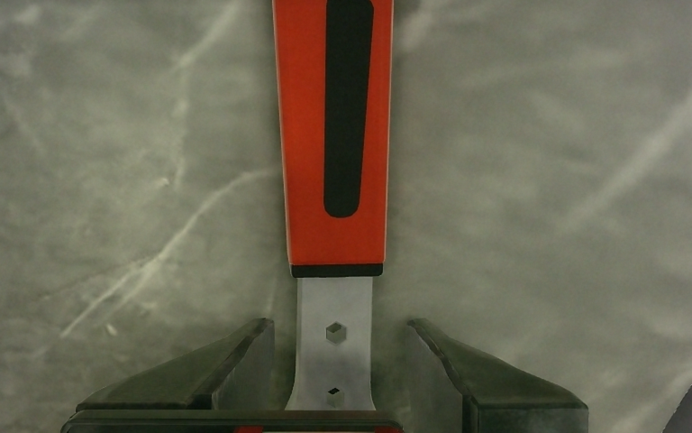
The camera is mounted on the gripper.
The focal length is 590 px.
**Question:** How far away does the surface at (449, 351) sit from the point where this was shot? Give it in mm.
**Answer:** It's roughly 147 mm from the lens.

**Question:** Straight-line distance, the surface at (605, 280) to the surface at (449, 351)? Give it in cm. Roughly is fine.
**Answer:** Just about 8 cm.

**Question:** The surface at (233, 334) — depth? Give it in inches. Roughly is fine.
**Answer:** Approximately 6 in.

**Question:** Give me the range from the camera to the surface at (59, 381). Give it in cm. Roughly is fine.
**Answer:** Roughly 20 cm.

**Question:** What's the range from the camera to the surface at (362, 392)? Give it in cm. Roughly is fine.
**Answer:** About 19 cm.

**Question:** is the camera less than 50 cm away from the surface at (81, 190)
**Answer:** yes

